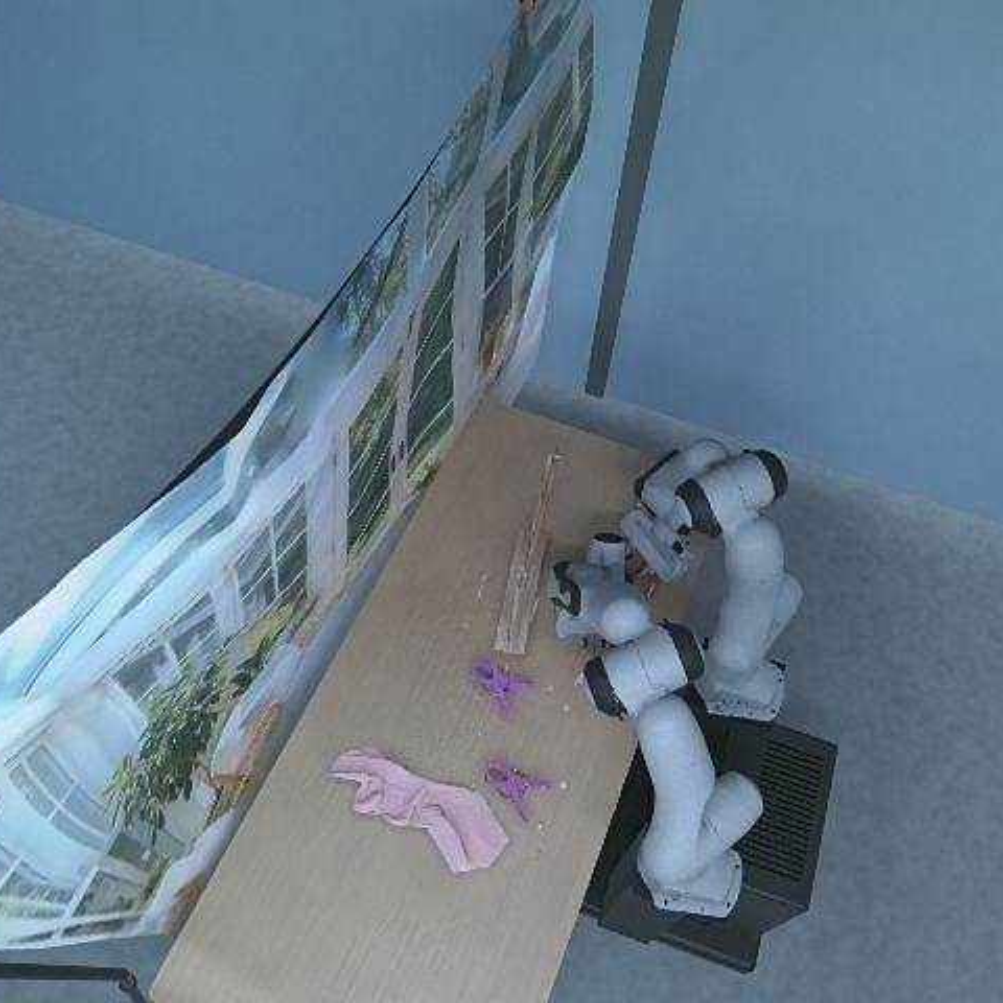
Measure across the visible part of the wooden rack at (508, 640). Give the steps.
Actual size ≈ 49.1 cm
Edges: (508, 653), (548, 453)
Size in pixels = sqrt((548 - 508)^2 + (653 - 453)^2) = 204 px
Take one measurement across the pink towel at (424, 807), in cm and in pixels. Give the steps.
Actual size ≈ 40.4 cm
Edges: (340, 755), (499, 854)
Size in pixels = sqrt((499 - 340)^2 + (854 - 755)^2) = 187 px
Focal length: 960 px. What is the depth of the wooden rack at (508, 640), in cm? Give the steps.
Distance = focal length * actual size / size in pixels = 960 * 49.1 / 204 = 231.1 cm
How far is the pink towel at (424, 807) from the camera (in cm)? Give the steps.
Distance = focal length * actual size / size in pixels = 960 * 40.4 / 187 = 207.4 cm
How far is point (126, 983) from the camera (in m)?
1.729
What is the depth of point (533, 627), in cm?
229.6
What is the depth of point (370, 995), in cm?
186.2
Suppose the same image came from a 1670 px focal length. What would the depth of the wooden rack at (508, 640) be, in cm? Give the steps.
Distance = focal length * actual size / size in pixels = 1670 * 49.1 / 204 = 401.9 cm
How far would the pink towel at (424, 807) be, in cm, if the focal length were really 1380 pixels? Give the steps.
Distance = focal length * actual size / size in pixels = 1380 * 40.4 / 187 = 298.1 cm
